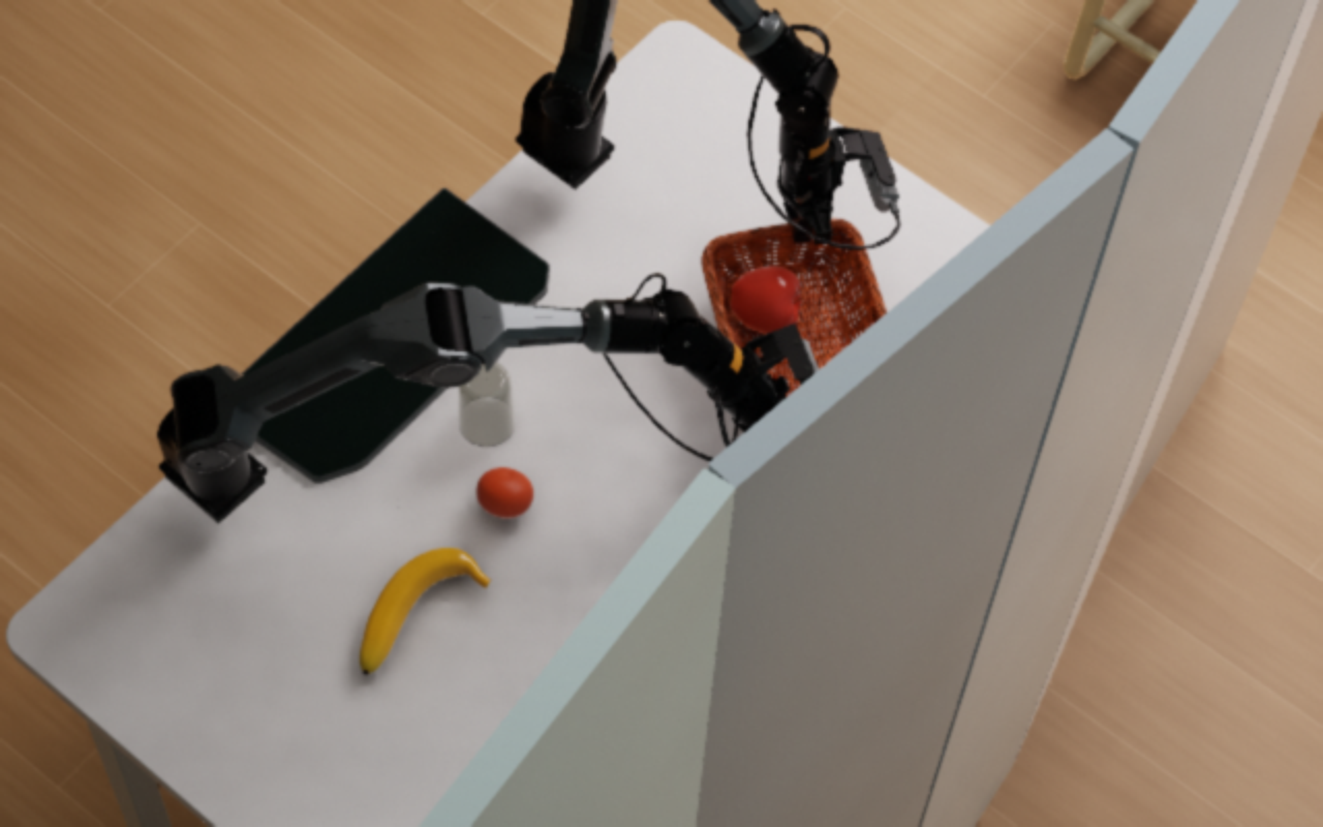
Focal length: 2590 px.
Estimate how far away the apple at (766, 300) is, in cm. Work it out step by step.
Physical size ≈ 8.2 cm
Edges: (731, 300), (801, 300)
Size in the image = 801 − 731 = 70 px
Depth = focal length × physical size ÷ size in the image = 2590 × 8.2 ÷ 70 = 303.4 cm
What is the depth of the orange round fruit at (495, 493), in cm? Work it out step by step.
Physical size ≈ 6.4 cm
Edges: (475, 493), (532, 493)
Size in the image = 532 − 475 = 57 px
Depth = focal length × physical size ÷ size in the image = 2590 × 6.4 ÷ 57 = 290.8 cm
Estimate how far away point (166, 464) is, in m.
2.872
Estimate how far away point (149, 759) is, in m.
2.784
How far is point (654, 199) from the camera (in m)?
3.177
